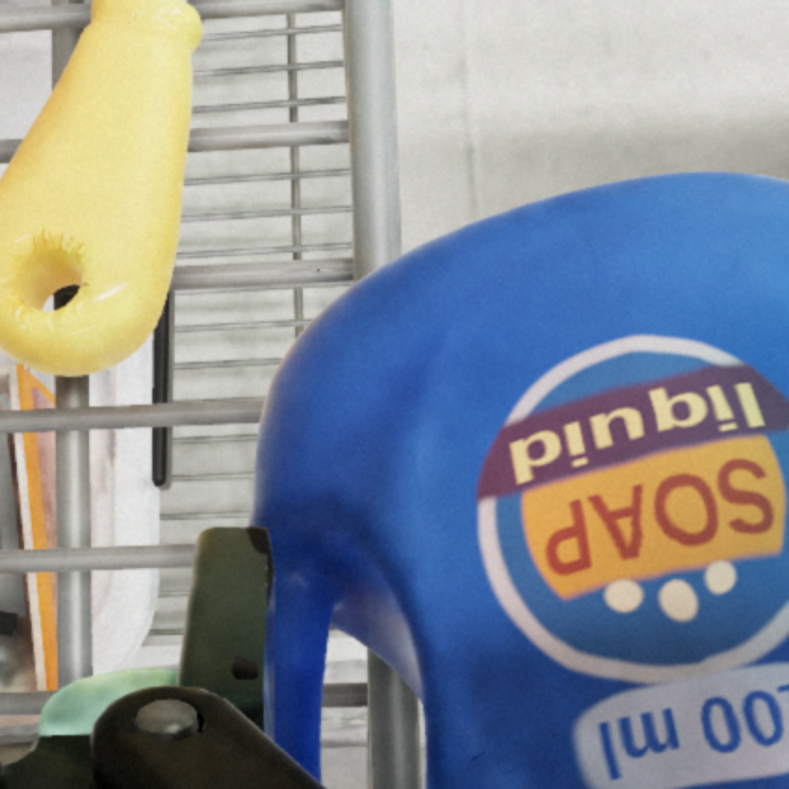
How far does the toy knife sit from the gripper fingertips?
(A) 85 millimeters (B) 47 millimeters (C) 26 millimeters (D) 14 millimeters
(A) 85 millimeters

